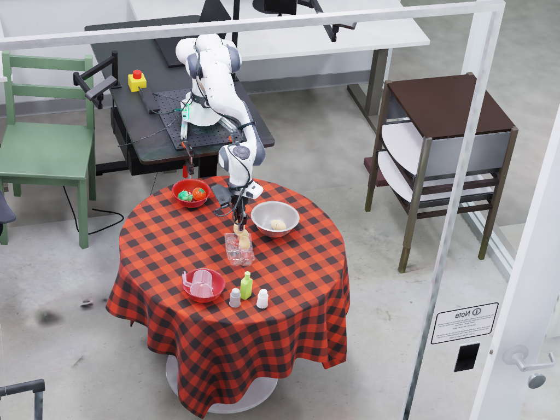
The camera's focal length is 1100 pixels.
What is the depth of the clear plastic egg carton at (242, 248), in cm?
444.2
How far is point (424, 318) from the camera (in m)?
3.239
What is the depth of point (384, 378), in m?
4.922
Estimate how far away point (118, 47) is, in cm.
535.7
